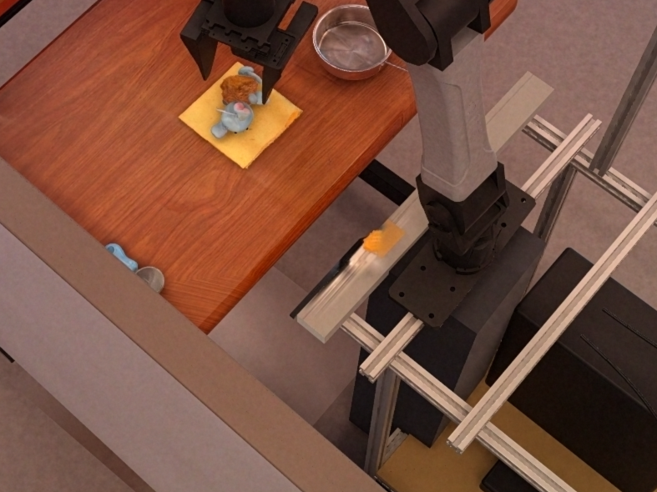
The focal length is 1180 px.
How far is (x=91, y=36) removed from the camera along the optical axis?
1435 millimetres

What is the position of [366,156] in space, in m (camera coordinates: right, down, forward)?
(0.044, -0.105, 1.380)

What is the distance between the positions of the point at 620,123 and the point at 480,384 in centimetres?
59.1

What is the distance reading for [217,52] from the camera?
1.430 meters

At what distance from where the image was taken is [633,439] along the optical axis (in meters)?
1.528

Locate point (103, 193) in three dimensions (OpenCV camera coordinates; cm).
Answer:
(-25.7, -6.0, 134.5)

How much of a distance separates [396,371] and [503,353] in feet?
1.207

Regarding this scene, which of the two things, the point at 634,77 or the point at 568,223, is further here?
the point at 568,223

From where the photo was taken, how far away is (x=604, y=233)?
2047 millimetres

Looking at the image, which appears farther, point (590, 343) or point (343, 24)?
point (343, 24)

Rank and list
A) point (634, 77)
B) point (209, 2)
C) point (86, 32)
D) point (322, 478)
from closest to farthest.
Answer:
1. point (322, 478)
2. point (634, 77)
3. point (209, 2)
4. point (86, 32)

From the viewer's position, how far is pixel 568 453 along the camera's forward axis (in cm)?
172.0

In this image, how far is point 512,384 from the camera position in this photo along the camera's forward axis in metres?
1.253

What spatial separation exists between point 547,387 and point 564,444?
15.5 centimetres

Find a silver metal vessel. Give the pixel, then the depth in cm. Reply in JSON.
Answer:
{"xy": [356, 39], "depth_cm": 144.3}

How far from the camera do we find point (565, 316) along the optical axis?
129.3cm

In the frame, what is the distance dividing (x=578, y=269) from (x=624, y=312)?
0.080 meters

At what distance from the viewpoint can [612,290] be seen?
4.938 feet
